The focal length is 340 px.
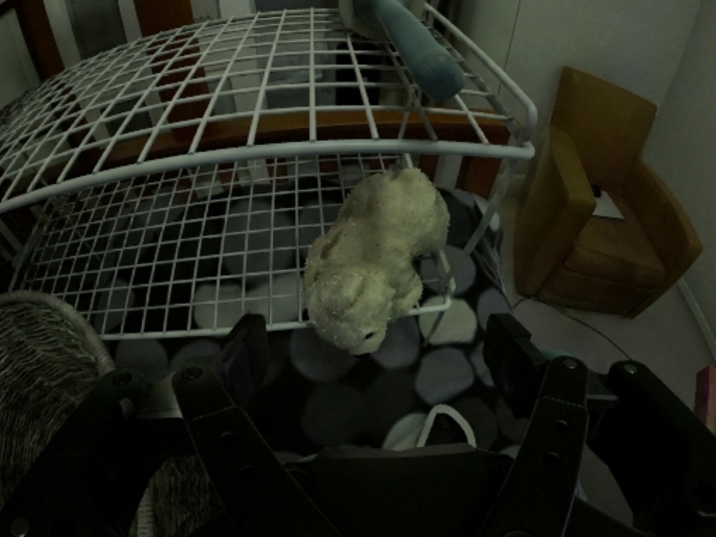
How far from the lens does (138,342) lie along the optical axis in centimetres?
41.6

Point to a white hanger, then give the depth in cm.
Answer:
(425, 429), 36.0 cm

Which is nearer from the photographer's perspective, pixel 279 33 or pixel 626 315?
pixel 279 33

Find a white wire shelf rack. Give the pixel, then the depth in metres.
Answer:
[270, 266], 0.320 metres

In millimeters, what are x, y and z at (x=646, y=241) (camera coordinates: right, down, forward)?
(1308, -124, 1128)

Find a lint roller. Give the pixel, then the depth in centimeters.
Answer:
(360, 14), 18.7 centimeters

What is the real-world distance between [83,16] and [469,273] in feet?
5.22

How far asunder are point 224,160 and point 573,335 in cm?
159.3

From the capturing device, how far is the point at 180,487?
19.3 centimetres

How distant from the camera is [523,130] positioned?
0.491 ft

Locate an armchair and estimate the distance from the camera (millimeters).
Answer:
(581, 153), 1309 millimeters

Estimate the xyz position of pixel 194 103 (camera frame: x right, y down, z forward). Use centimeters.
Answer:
(-26.4, -26.7, 45.4)

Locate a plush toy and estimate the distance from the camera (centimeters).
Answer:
(410, 208), 26.1 centimeters

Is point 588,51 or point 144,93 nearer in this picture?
point 144,93

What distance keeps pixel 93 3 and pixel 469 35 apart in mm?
1481

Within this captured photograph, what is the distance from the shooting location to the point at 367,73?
5.524 feet

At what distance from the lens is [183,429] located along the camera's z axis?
6.8 centimetres

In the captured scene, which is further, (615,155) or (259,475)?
(615,155)

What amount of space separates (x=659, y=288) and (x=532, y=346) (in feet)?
5.28

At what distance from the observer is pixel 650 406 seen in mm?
53

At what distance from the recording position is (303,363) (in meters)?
0.40

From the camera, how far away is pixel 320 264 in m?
0.26
